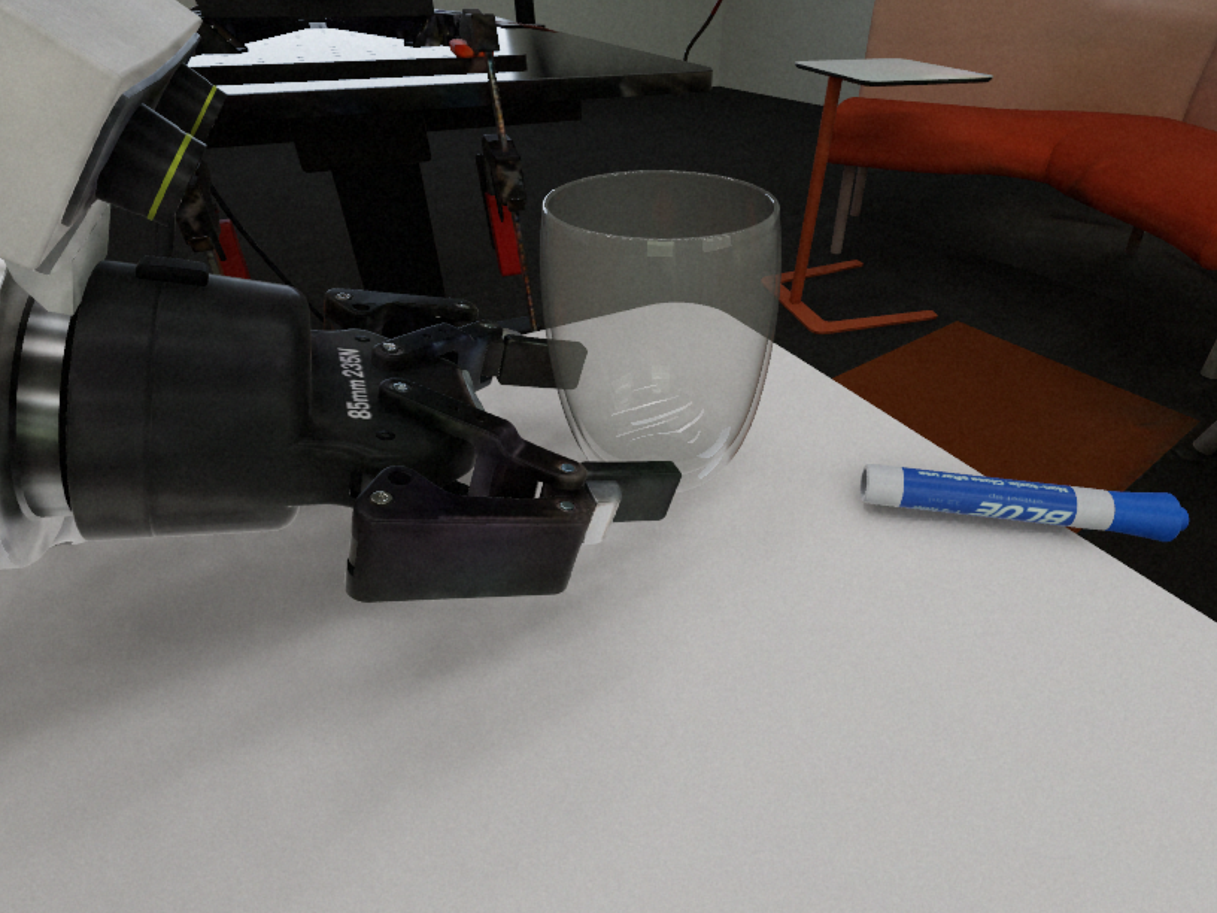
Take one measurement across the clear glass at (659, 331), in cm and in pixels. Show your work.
Physical size ≈ 8.0 cm
Endpoints: (545, 331), (775, 331)
Apparent size = 775 − 545 = 230 px
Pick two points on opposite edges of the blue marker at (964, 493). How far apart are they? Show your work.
Physical size ≈ 9.5 cm
Endpoints: (860, 482), (1114, 511)
Apparent size = √((1114 − 860)² + (511 − 482)²) = 256 px
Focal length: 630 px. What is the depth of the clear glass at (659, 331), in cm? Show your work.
Depth = focal length × physical size / apparent size = 630 × 8.0 / 230 = 21.9 cm
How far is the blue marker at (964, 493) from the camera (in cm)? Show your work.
Depth = focal length × physical size / apparent size = 630 × 9.5 / 256 = 23.4 cm
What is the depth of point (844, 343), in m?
1.690
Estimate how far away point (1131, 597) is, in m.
0.223
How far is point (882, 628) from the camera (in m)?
0.211
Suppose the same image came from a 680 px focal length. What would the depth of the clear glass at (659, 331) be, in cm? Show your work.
Depth = focal length × physical size / apparent size = 680 × 8.0 / 230 = 23.7 cm
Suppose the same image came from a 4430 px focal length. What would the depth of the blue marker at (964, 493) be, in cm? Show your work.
Depth = focal length × physical size / apparent size = 4430 × 9.5 / 256 = 164.4 cm
